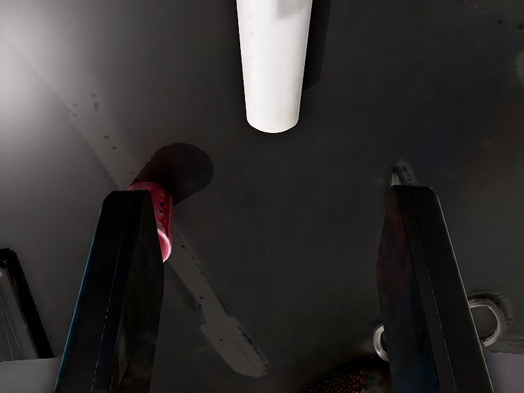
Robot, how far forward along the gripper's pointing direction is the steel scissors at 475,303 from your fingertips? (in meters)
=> 0.054 meters
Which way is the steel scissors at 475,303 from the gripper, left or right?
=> right
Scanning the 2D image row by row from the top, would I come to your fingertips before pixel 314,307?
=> yes
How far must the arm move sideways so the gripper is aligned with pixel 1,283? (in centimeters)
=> 8.2 centimeters to the left
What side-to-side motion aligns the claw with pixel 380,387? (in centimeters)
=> 4.0 centimeters to the right
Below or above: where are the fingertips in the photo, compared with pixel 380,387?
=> above
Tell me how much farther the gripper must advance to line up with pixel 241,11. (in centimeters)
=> 5.2 centimeters
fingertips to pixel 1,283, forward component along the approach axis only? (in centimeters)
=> 5.4 centimeters
